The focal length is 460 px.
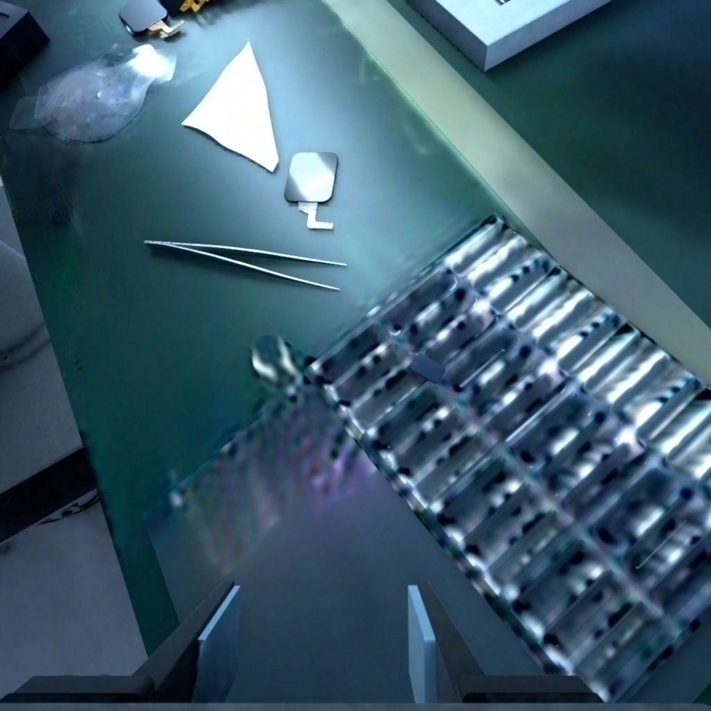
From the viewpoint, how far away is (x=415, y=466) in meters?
0.250

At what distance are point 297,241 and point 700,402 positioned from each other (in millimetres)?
252

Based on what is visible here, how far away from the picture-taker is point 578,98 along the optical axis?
33.8 cm

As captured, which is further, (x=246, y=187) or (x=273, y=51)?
(x=273, y=51)

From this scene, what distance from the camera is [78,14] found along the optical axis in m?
0.438

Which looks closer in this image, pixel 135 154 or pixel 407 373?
pixel 407 373

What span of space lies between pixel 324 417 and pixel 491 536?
0.108 metres

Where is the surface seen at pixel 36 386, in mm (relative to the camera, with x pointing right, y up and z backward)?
(-467, -45, -678)

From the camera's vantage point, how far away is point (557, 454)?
238mm

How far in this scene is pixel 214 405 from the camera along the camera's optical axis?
0.920 feet

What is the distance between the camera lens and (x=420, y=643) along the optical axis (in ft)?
0.428

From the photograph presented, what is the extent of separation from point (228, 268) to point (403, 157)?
14.6cm

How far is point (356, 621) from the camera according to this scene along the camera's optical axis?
229 mm

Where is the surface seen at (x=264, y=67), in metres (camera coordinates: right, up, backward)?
(-0.074, 0.237, -0.380)

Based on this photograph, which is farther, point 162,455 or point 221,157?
point 221,157

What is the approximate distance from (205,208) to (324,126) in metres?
0.108

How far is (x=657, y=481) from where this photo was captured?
0.757 ft
